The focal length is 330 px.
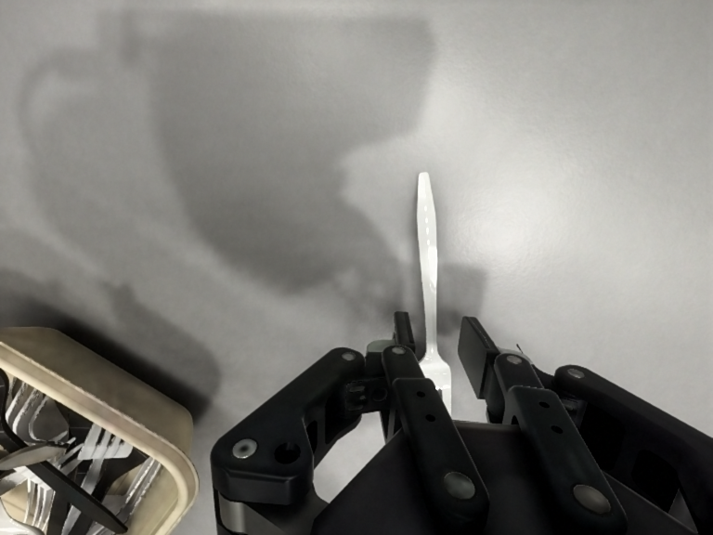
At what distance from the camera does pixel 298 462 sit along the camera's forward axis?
2.87 inches

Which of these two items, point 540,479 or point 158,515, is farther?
point 158,515

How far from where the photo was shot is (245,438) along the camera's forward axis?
3.09 inches

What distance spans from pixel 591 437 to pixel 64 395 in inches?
8.43

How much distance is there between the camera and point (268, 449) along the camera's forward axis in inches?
2.99

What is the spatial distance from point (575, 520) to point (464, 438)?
27 millimetres

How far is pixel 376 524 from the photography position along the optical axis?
0.063 meters

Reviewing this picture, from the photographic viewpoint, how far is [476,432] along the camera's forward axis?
3.44 inches

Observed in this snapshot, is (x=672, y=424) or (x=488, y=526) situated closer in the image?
(x=488, y=526)

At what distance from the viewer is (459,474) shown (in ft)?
0.218

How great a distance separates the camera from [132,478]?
0.728ft

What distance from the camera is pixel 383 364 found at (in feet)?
0.381

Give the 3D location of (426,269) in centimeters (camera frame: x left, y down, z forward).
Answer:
(-3.5, 0.1, 16.2)

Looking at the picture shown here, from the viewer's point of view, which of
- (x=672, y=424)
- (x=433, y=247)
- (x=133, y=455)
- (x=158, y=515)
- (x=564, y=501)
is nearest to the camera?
(x=564, y=501)

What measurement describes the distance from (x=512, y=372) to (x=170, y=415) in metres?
0.179

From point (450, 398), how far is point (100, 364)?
20.0 centimetres

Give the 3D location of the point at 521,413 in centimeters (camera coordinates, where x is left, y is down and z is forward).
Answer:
(-4.4, 3.9, 8.8)
